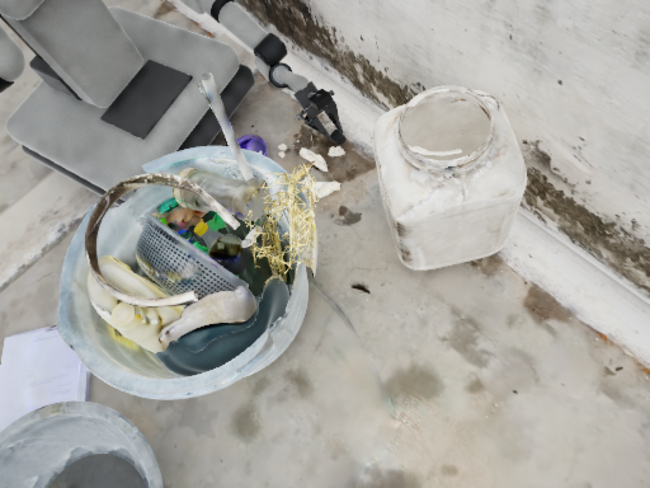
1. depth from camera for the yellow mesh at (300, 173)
34.4 inches.
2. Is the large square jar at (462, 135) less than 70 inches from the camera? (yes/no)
Yes.
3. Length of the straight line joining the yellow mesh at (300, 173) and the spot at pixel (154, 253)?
13.1 inches.
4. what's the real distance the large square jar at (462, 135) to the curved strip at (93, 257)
29.5 inches.
